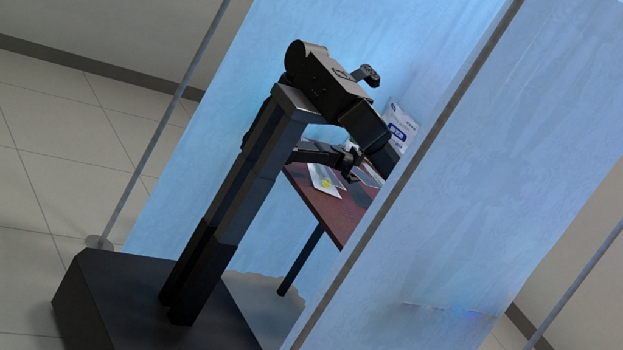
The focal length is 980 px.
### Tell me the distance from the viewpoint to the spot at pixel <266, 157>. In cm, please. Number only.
303

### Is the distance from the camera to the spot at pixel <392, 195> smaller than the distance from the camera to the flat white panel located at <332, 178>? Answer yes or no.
yes

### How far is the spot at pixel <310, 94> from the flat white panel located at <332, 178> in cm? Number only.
60

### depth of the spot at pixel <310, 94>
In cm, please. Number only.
306

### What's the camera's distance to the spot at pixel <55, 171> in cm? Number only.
423

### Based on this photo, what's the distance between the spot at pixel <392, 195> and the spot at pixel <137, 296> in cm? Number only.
109

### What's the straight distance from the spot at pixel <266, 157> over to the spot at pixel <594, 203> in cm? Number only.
263

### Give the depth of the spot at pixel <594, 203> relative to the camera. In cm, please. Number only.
510

